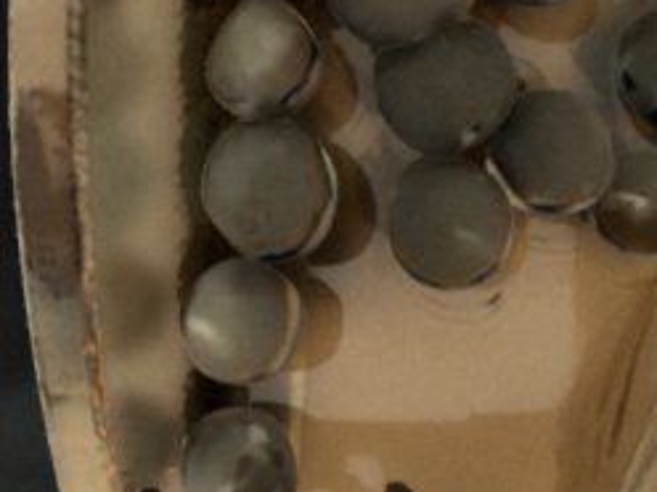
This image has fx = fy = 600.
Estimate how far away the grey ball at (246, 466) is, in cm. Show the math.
Real span: about 2.8 cm
Edge pixels: (180, 466), (296, 466)
Span in the image = 296 - 180 = 116 px
Depth = focal length * real span / span in the image = 600 * 2.8 / 116 = 14.5 cm
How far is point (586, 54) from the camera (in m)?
0.123
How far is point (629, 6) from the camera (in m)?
0.117
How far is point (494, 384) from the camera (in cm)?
16.0
